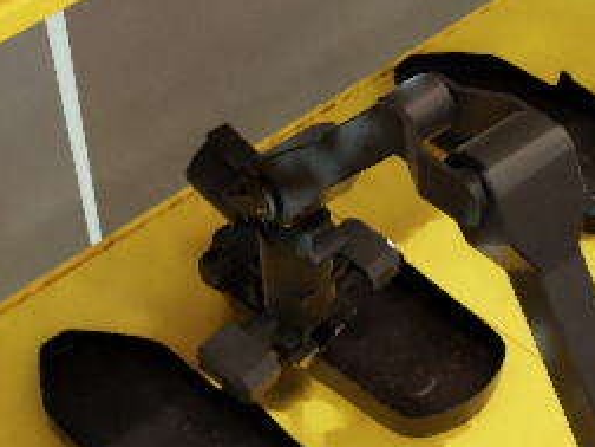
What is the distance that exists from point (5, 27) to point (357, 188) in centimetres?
97.4

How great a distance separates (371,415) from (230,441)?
0.405 ft

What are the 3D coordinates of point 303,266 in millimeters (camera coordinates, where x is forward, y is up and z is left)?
(1289, -33, -5)

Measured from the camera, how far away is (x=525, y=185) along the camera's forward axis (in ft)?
3.304

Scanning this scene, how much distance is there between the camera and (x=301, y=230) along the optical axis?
126.6 cm

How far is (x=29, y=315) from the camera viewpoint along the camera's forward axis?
155.7 centimetres

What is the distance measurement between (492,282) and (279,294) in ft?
1.018

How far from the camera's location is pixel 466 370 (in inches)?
57.57

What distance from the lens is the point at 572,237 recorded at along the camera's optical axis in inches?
40.83

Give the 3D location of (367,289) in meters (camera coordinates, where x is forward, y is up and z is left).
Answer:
(1.542, -0.061, -0.064)

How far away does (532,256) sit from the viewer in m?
1.020

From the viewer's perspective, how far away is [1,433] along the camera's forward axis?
1457mm

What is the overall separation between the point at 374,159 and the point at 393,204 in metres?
0.533

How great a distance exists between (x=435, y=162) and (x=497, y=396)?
0.492 metres

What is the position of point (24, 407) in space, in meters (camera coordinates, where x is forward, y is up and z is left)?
(1.477, -0.161, 0.237)

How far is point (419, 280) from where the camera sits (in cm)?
150.7

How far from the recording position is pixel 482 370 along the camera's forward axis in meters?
1.458
